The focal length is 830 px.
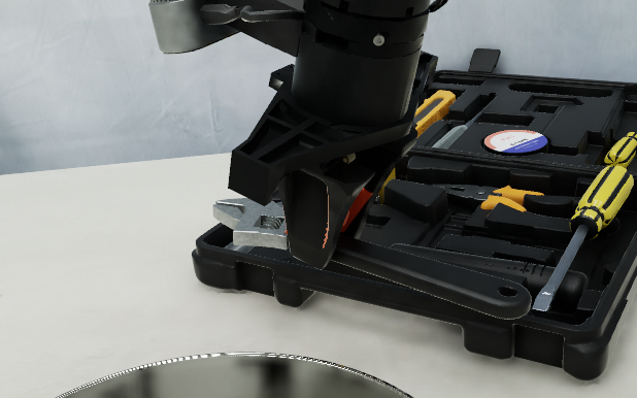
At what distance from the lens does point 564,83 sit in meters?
0.788

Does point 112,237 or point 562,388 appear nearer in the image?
point 562,388

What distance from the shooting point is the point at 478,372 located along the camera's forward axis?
1.456ft

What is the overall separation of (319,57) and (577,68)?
1.836 ft

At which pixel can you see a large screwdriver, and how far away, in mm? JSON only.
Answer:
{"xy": [594, 207], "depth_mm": 523}

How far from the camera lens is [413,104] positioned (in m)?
0.405

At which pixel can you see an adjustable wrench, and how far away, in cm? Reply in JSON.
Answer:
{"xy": [411, 271], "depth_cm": 41.7}

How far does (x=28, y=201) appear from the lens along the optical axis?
2.341 ft

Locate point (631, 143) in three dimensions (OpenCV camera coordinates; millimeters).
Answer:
(246, -43, 657)

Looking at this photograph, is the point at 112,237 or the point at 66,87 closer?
the point at 112,237

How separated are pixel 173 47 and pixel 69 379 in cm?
20.6

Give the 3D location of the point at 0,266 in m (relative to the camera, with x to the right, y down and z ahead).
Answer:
(-0.235, 0.050, 0.604)

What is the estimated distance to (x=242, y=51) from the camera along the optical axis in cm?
83.2

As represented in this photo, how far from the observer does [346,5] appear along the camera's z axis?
35.3cm

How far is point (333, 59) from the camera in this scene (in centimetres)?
36.4

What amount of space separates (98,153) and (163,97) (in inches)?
3.82

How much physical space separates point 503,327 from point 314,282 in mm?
117

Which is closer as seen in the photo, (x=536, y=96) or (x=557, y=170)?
(x=557, y=170)

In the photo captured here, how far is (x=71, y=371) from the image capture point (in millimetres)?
475
